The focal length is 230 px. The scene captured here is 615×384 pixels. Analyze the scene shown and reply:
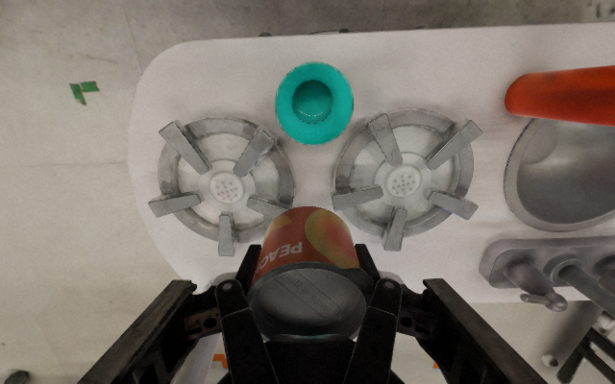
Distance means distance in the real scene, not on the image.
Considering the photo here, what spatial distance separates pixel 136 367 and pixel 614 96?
0.851 feet

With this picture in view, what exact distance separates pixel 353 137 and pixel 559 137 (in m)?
0.269

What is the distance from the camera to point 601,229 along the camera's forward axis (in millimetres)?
258

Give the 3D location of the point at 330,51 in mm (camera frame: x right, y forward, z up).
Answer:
(18, 190, 115)

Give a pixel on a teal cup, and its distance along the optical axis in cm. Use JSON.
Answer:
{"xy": [322, 113], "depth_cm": 20.6}

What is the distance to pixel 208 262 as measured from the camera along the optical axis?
275mm

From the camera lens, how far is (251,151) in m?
0.197

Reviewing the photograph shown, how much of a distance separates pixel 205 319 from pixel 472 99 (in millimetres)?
256

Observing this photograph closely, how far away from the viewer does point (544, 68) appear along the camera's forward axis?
0.640 feet

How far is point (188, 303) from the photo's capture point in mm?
102

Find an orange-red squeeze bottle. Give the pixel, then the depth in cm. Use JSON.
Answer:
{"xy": [571, 89], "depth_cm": 15.2}

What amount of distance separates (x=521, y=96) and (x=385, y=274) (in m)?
0.187

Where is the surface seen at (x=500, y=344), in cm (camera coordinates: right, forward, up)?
(6.5, 7.9, -5.1)

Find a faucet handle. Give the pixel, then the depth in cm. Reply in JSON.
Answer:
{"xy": [540, 286], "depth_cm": 22.8}

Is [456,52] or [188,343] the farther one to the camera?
[456,52]

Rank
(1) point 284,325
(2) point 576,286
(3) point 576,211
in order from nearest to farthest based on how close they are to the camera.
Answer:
(1) point 284,325 → (2) point 576,286 → (3) point 576,211

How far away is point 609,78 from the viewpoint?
135 mm

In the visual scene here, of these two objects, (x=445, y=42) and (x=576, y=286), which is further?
(x=576, y=286)

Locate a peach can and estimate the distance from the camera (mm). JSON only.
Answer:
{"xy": [302, 234], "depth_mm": 128}

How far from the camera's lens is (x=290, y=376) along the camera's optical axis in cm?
7.5

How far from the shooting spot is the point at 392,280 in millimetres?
114
